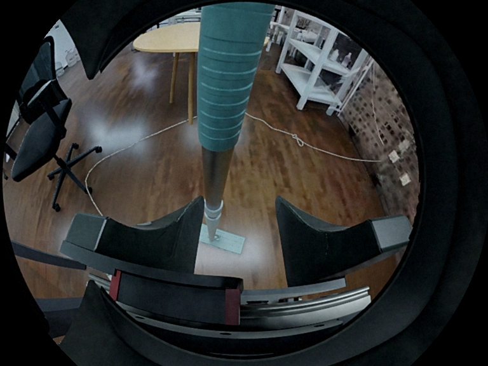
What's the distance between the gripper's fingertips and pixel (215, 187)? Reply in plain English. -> Straight-line range from the fingertips to pixel (215, 187): 0.022m.
